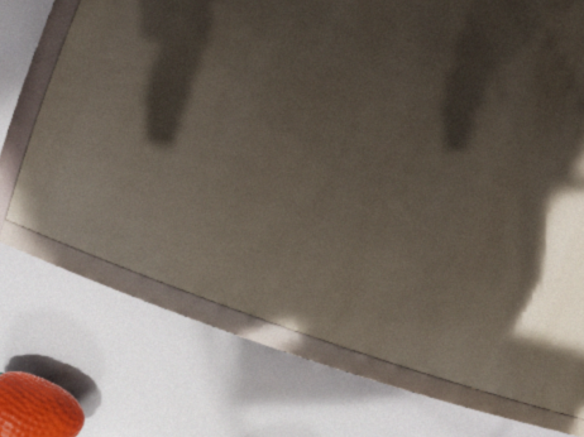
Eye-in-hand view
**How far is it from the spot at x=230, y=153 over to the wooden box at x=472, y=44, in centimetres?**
Around 9.0 centimetres

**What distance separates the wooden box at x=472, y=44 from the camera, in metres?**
Around 0.167 metres

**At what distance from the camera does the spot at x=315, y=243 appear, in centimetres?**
Around 17.2 centimetres

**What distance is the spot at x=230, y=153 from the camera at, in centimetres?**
Around 16.4 centimetres

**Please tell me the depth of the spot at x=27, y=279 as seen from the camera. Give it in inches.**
Around 8.4 inches

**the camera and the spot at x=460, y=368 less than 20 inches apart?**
Yes

